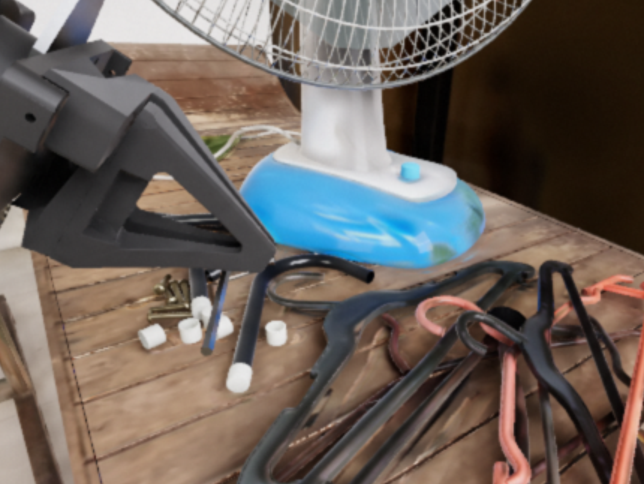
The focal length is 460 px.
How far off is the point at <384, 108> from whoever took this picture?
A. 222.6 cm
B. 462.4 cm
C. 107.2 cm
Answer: C
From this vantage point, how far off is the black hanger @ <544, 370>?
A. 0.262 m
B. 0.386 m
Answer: A
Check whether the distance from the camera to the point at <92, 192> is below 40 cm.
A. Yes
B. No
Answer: A
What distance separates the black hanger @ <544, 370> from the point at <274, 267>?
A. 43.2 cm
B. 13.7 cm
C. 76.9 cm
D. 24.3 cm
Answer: D
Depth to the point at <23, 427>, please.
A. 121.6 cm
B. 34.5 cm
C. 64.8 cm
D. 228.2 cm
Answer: C
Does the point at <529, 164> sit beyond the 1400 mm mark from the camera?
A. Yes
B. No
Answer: B
